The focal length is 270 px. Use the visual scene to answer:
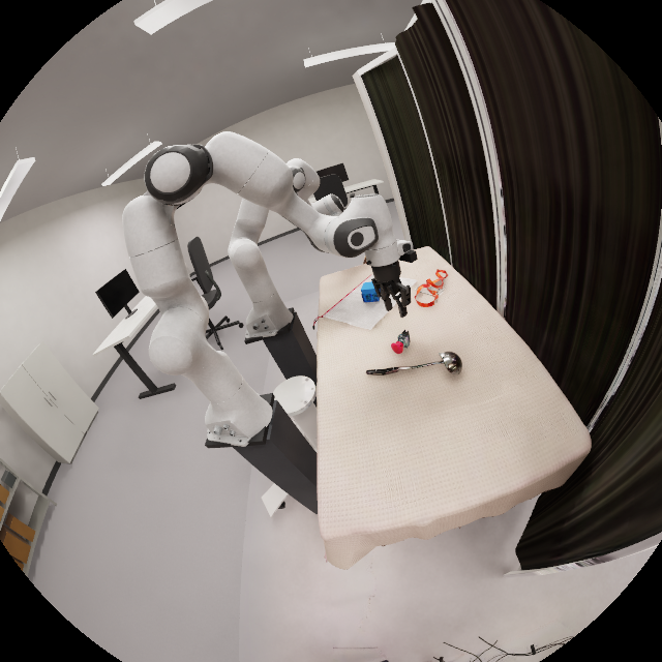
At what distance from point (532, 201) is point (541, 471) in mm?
642

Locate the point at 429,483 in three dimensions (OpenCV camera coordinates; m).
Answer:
(0.192, 0.297, 0.442)

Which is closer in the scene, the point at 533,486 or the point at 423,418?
the point at 533,486

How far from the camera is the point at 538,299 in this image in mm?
654

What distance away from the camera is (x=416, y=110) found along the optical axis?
884 mm

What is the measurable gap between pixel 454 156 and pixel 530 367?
29.24 inches

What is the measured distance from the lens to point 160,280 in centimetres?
43.1

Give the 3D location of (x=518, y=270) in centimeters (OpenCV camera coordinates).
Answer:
(57.8, -18.6, 67.7)

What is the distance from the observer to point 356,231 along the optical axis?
21.74 inches

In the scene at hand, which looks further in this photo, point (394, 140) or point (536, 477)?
point (394, 140)

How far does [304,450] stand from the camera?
33.86 inches

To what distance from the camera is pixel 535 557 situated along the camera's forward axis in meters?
0.426

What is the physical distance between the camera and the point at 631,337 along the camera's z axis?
0.374 metres

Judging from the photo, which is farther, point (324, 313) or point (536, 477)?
point (324, 313)

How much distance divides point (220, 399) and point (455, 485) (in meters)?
0.550

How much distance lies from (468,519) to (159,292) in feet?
2.601

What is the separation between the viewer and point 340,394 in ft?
2.340
